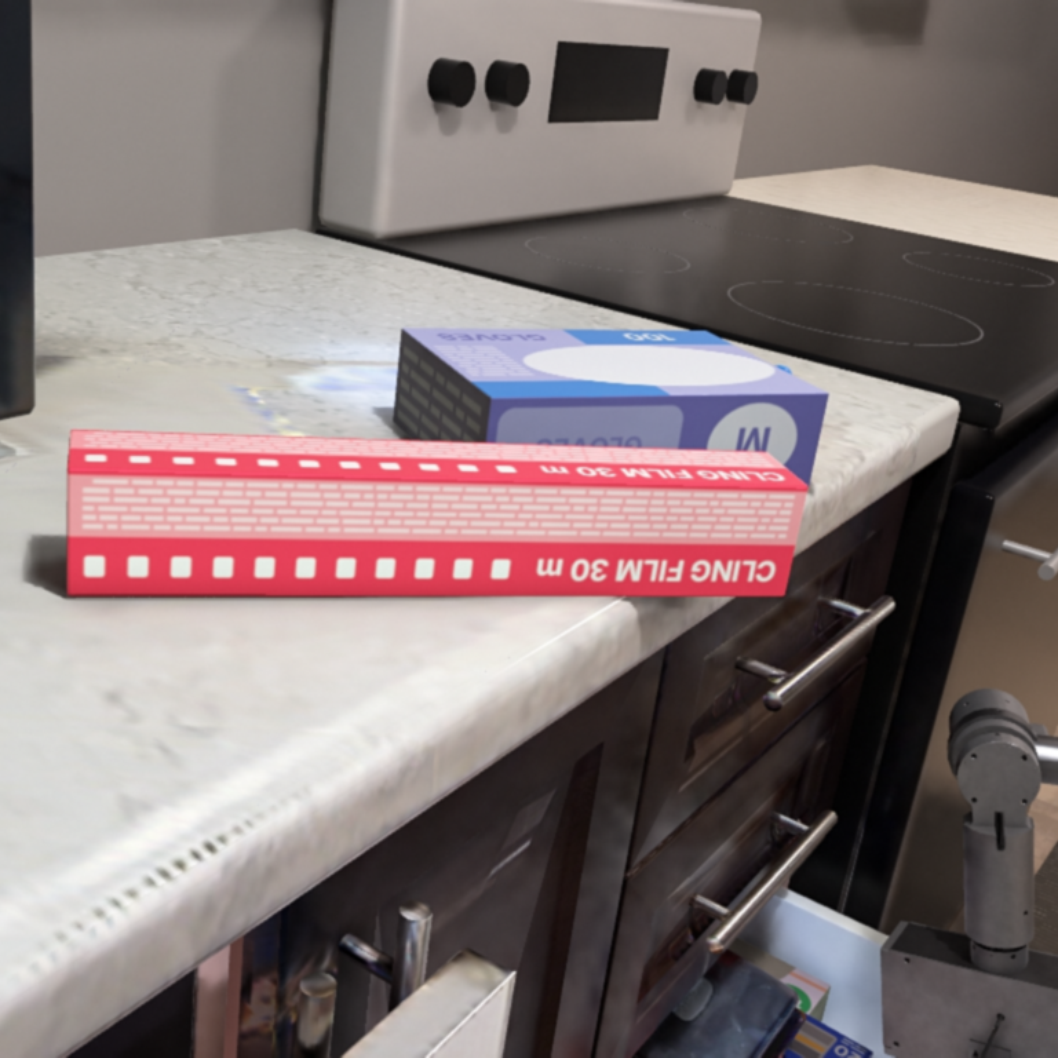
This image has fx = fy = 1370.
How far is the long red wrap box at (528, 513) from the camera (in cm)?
55.8
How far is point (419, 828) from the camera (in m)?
0.540
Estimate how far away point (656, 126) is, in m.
1.591
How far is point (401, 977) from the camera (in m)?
0.497
